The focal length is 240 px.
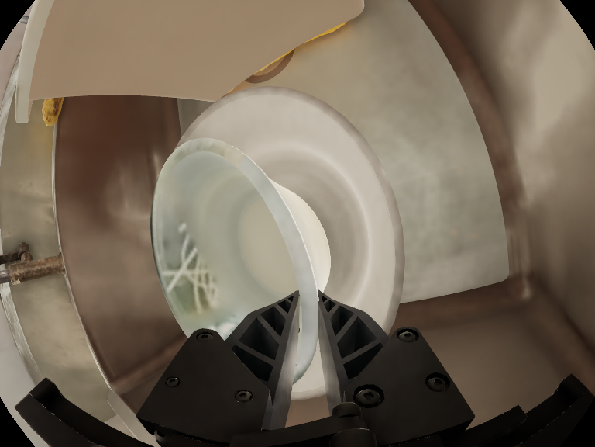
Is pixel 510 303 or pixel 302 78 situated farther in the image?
pixel 302 78

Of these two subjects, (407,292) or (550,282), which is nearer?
(550,282)

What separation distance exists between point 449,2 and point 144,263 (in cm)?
53.8

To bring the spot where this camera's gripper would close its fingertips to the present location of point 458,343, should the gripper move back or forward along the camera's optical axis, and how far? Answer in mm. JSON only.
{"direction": "forward", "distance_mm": 56}

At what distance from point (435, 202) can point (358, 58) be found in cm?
19.8

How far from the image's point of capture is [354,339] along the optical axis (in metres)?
0.075

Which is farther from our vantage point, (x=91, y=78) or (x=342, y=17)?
(x=342, y=17)

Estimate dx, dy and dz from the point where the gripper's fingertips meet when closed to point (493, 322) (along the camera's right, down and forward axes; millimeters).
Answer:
(199, 61, 55)

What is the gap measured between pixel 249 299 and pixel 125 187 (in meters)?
0.289

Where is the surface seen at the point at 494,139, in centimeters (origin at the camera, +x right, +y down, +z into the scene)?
(21.3, -9.1, 18.3)

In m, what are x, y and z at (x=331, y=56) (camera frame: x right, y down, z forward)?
(0.045, -0.219, 0.256)

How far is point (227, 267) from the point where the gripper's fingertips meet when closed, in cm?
12.7

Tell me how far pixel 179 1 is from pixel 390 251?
0.255 meters

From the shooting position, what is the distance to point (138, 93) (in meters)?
0.223

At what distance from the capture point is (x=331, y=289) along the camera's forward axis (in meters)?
0.197

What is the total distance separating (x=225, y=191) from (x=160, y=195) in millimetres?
56

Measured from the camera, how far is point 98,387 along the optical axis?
0.746 feet

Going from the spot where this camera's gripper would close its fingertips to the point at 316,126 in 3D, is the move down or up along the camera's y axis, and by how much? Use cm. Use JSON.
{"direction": "up", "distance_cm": 10.0}

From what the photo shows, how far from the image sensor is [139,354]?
264 millimetres

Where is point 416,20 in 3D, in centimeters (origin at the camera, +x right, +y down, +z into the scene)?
(15.0, -25.6, 19.5)

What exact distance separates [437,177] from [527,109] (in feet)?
0.411

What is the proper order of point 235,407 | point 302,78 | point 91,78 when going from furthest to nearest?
point 302,78 → point 91,78 → point 235,407

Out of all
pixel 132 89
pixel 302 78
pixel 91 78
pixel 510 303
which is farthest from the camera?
pixel 302 78

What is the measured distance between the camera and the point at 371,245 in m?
0.141

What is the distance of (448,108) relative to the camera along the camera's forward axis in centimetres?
20.4

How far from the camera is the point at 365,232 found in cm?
17.0

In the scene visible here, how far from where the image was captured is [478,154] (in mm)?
197
